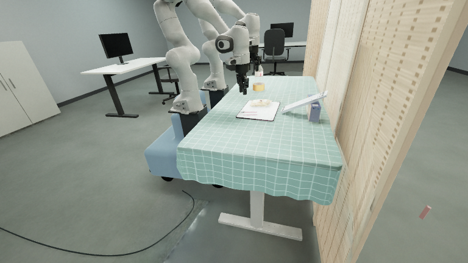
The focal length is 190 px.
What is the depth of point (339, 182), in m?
0.81
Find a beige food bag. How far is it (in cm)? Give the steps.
Position in the image: (267, 102)
Edge pixels: (251, 102), (270, 102)
Span in pixels = 270 - 251 = 19 px
Real span: about 12.6 cm
Depth = focal length * real span / span in pixels = 190 * 12.6 / 19 = 126.0 cm
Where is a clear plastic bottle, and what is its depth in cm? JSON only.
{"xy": [258, 77], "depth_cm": 150.1}
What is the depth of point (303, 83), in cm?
167.7
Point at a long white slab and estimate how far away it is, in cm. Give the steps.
Position in the image: (285, 109)
Edge pixels: (281, 111), (327, 93)
Span in pixels = sqrt((327 - 281)^2 + (111 - 93)^2) = 49 px
Real span: about 26.3 cm
Depth = focal length * real span / span in pixels = 190 * 26.3 / 49 = 102.0 cm
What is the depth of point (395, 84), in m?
0.45
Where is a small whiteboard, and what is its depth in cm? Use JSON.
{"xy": [274, 106], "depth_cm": 122.3}
